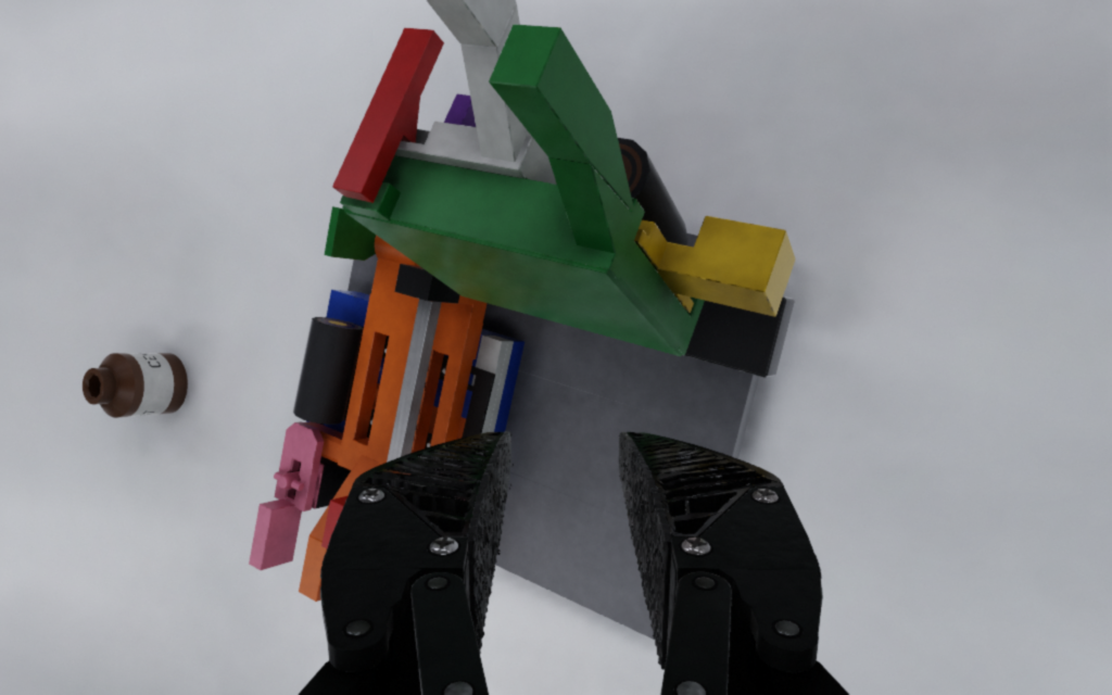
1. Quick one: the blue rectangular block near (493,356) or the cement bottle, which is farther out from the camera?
The cement bottle.
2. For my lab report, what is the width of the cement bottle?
39 millimetres.
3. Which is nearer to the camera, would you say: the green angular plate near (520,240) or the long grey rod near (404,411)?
The green angular plate.
